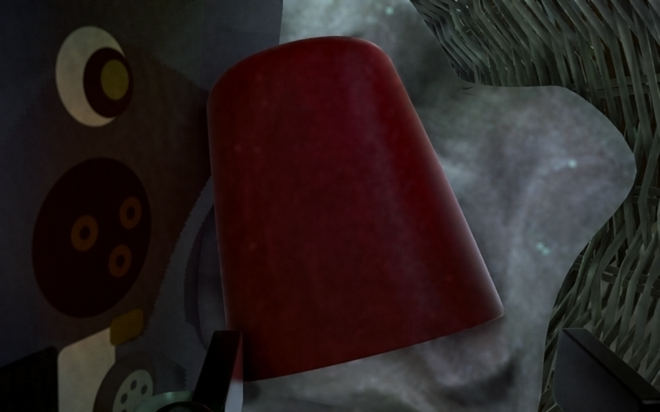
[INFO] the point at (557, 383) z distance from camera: 6.1in
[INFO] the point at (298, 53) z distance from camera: 6.3in
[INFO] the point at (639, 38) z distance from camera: 6.4in
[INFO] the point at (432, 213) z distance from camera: 6.0in
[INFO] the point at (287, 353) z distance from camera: 5.5in
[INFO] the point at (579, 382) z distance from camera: 5.7in
